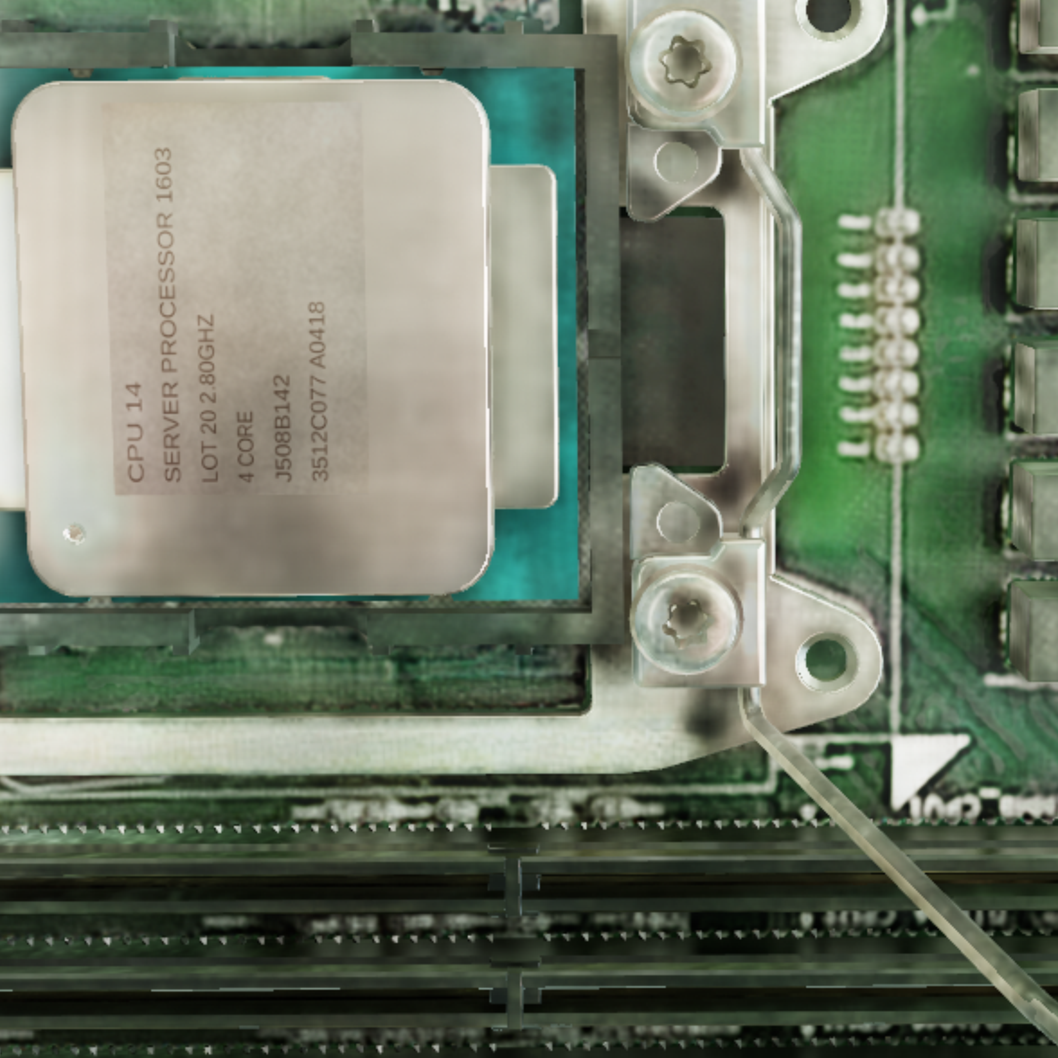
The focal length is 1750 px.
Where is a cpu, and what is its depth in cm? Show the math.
Pixel: (402, 290)
Opposite edges: (258, 66), (262, 600)
Size in the image = sqrt((262 - 258)**2 + (600 - 66)**2) = 534 px
Physical size ~ 4.4 cm
Distance from the camera = focal length * physical size / size in the image = 1750 * 4.4 / 534 = 14.4 cm
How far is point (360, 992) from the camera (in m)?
0.154
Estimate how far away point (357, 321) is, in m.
0.143
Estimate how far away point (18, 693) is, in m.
0.154
